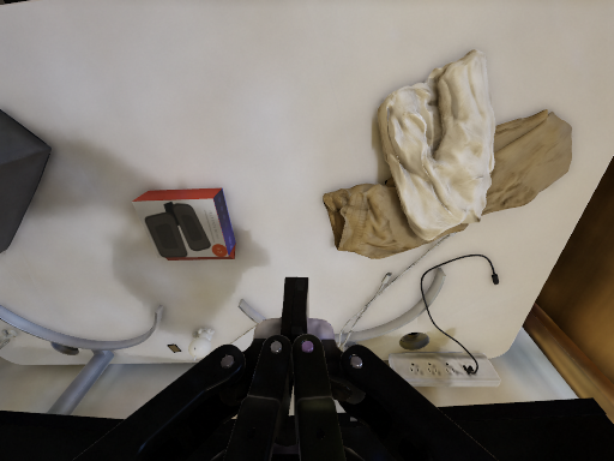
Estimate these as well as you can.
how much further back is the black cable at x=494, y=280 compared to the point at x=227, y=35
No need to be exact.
approximately 17 centimeters
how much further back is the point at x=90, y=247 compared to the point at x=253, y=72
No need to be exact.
approximately 16 centimeters
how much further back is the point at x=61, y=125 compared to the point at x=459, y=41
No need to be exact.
approximately 7 centimeters
